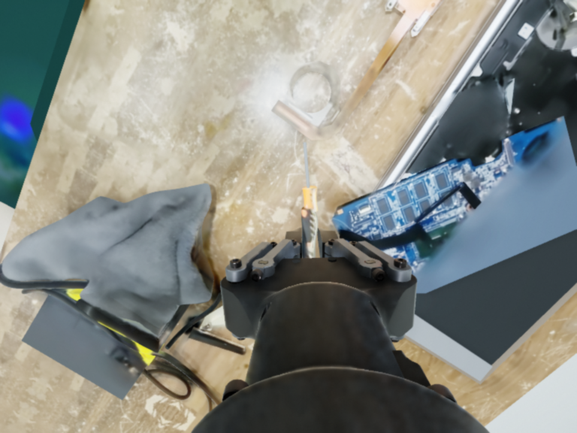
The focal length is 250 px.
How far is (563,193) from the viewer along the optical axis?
0.22 metres

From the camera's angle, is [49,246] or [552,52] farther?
[49,246]

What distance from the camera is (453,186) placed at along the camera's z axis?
8.82 inches

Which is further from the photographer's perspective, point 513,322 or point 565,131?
point 513,322

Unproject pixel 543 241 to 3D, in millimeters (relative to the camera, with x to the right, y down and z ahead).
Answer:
(235, 23, 233)

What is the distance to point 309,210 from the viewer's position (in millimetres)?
217

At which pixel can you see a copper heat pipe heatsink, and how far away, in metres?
(412, 10), 0.202 metres

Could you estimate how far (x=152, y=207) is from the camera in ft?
0.79

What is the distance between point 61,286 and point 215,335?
0.16 metres

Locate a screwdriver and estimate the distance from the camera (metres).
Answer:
(310, 230), 0.222 metres

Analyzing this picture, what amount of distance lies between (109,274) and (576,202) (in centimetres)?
42.0

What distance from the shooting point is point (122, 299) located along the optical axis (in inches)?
7.87

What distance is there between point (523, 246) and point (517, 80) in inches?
5.74

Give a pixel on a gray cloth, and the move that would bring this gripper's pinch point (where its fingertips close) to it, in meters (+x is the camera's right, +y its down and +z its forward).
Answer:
(131, 294), offset (-0.149, 0.052, -0.027)

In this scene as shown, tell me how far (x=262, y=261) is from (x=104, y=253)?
0.624ft

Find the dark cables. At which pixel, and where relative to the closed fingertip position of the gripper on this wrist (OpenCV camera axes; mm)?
(185, 374), offset (-141, 175, 65)

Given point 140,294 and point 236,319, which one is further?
point 140,294

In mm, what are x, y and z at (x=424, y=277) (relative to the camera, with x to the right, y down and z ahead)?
(133, 60, 246)

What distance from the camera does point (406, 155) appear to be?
0.22 metres

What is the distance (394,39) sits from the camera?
208 millimetres

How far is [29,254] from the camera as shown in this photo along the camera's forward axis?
26.1cm
